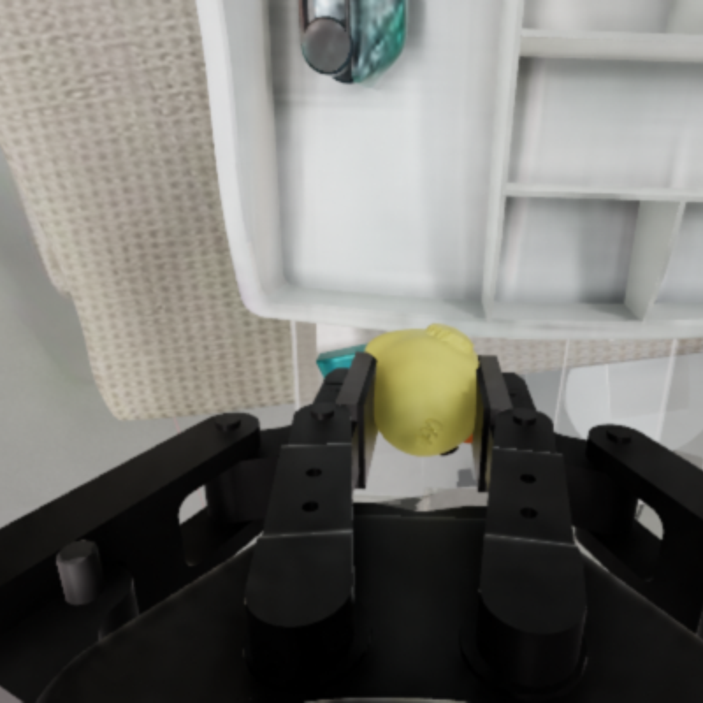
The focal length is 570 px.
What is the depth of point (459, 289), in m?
0.234
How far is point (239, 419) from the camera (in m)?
0.115
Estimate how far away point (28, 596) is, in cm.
7.7
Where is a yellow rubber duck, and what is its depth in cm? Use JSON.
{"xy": [422, 396], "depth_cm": 13.8}
